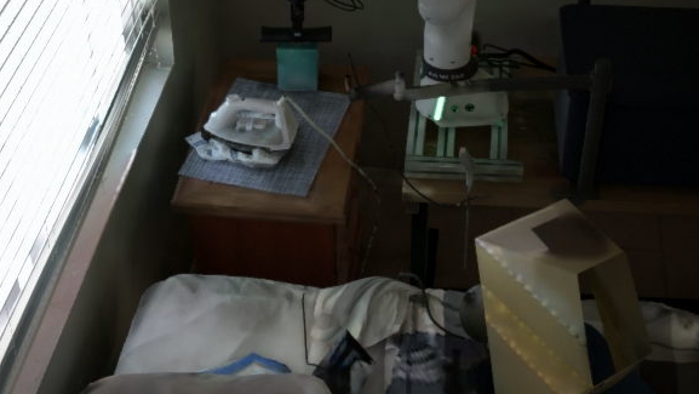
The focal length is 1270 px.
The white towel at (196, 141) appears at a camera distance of 3.23 m.
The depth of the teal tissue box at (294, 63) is 3.37 m.
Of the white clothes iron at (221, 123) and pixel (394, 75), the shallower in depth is the white clothes iron at (221, 123).
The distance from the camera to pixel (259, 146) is 3.16 m.
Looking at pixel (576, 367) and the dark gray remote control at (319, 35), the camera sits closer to pixel (576, 367).
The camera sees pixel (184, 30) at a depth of 3.41 m.
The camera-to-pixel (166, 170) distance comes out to 3.33 m.
